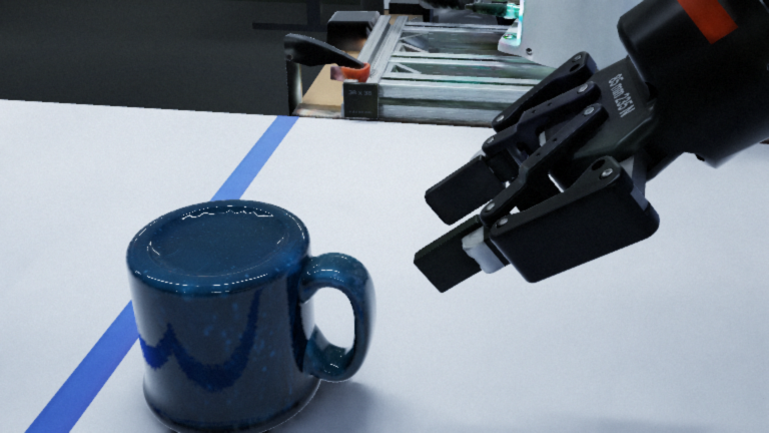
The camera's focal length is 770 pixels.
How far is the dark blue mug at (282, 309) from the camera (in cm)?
39.3
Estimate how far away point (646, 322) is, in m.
0.49
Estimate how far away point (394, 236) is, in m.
0.59
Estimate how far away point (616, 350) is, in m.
0.47
